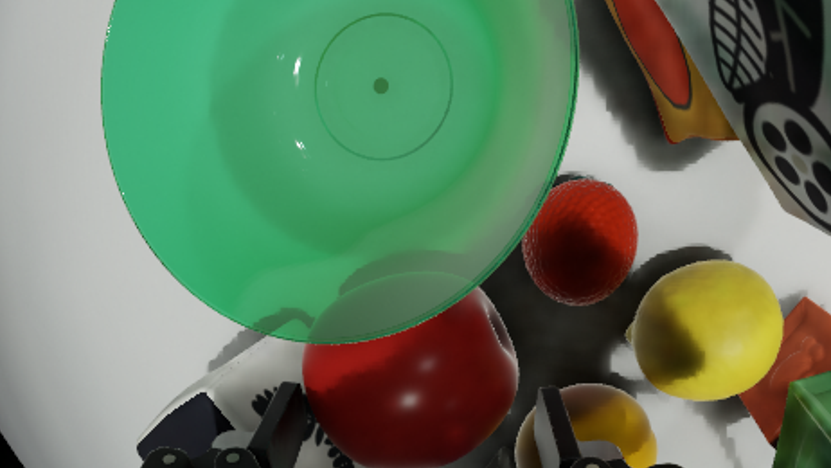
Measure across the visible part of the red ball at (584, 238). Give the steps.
Real span ≈ 4.4 cm
Edges: (551, 298), (613, 187)
Span in pixels = √((613 - 551)² + (298 - 187)²) = 127 px
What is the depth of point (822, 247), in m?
0.16
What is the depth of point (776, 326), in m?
0.13
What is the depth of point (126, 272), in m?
0.24
